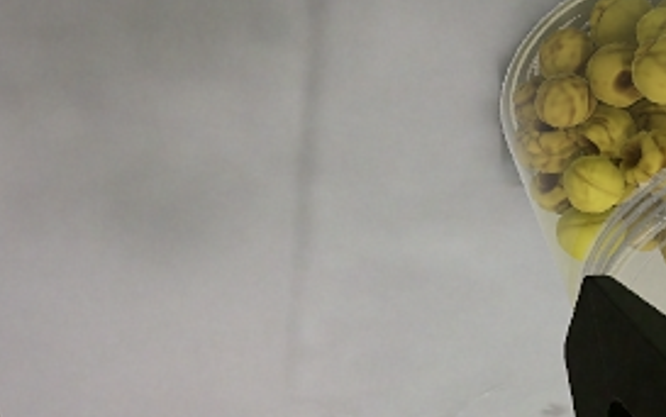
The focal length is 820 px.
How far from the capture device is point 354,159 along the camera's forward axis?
338mm

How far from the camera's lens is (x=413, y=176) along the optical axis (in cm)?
34.5

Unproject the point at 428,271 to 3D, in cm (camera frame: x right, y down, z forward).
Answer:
(4.2, 2.8, 37.8)

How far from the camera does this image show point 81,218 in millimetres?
351

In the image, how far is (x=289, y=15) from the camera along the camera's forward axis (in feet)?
0.979

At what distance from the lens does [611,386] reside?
0.309 feet

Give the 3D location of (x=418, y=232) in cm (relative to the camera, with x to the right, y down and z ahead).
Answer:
(3.7, 1.0, 36.3)

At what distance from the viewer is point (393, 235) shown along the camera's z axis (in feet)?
1.193

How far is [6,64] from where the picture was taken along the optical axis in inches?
12.01

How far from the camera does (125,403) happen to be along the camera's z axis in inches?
16.75

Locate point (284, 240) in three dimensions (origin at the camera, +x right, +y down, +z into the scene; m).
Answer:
(-0.022, 0.014, 0.363)

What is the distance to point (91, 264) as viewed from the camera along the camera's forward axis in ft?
1.205
